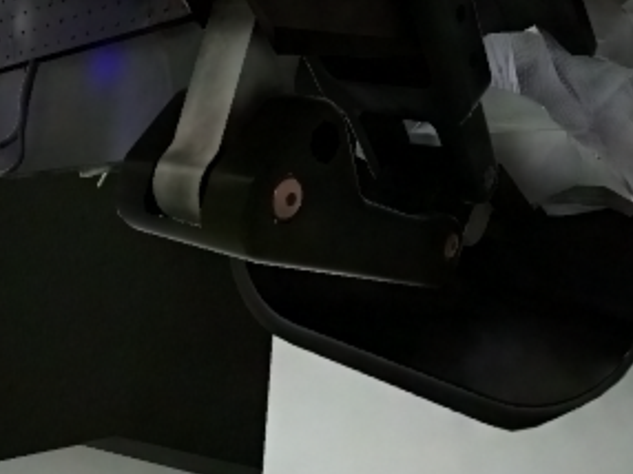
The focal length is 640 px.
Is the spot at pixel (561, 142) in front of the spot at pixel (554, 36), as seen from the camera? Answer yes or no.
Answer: Yes
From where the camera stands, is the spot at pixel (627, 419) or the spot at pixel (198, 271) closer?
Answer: The spot at pixel (627, 419)
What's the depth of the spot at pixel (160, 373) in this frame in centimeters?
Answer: 178.0 centimeters
